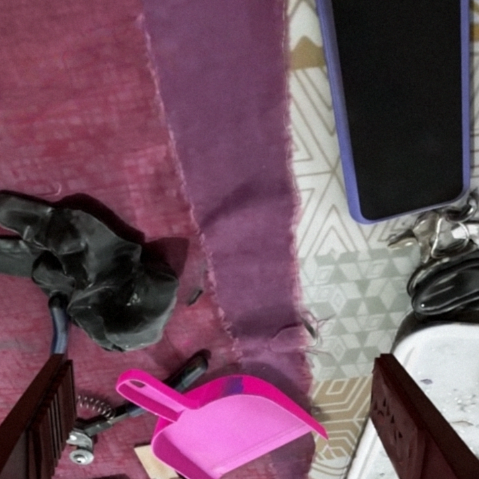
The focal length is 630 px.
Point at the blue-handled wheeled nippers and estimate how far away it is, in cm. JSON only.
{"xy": [84, 449], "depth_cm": 56.9}
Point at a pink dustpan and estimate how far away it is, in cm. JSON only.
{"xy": [220, 414], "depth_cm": 55.5}
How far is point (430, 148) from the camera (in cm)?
38.4
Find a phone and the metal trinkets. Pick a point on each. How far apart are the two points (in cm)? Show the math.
Phone: pixel (385, 58), depth ≈ 34.9 cm
Metal trinkets: pixel (423, 228), depth ≈ 43.0 cm
Offset across the image ≈ 9.8 cm
Depth offset = 43.0 - 34.9 = 8.1 cm
Distance = √(offset across the image² + depth offset²) = √(9.8² + 8.1²) = 12.7 cm
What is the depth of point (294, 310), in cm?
48.1
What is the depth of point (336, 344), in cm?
50.5
